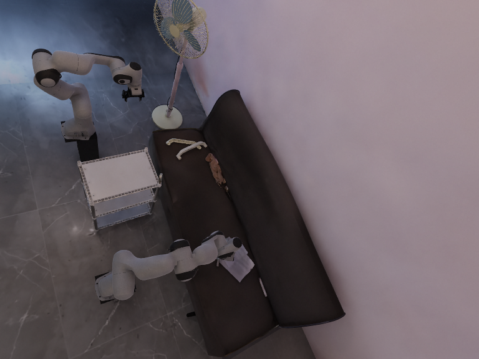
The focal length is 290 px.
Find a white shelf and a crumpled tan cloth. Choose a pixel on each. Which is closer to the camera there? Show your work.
White shelf: pixel (120, 183), depth ≈ 191.2 cm
Crumpled tan cloth: pixel (208, 158), depth ≈ 259.1 cm
Compare the depths: 191.2 < 259.1
Closer: white shelf
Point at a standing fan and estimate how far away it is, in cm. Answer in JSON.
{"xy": [183, 8], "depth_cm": 179.8}
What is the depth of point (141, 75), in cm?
185.9
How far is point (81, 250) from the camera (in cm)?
222.4
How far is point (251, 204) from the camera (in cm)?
229.7
